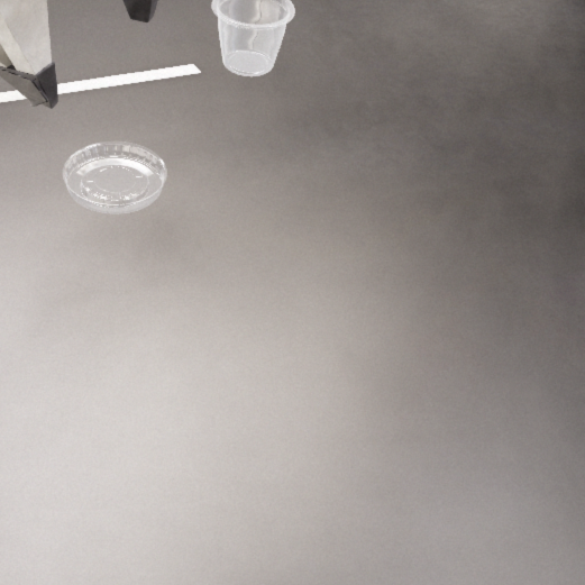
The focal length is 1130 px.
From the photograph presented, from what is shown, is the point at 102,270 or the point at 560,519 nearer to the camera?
the point at 560,519

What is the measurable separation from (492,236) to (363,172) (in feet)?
0.23

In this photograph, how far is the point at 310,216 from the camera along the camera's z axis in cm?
51.0

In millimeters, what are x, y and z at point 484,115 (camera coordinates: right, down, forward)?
(100, -93, 586)

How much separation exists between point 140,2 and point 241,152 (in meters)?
0.10

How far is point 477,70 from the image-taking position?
619 millimetres

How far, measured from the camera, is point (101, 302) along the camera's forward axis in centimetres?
45.6

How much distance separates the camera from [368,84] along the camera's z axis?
0.60 meters

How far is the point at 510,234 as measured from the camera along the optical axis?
0.52 m

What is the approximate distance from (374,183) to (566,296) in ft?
0.34

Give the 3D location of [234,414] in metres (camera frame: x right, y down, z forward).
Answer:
(-0.022, 0.045, 0.421)

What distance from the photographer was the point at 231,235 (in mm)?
495

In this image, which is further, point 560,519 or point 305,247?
point 305,247

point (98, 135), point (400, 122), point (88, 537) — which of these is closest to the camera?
point (88, 537)

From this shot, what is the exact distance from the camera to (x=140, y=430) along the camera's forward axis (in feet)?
1.35

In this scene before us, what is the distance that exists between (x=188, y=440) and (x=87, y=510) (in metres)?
0.04

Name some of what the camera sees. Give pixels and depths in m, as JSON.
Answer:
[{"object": "cup lid", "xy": [120, 171], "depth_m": 0.512}, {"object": "clear plastic cup", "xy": [267, 18], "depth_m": 0.597}]

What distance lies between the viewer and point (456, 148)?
1.842ft
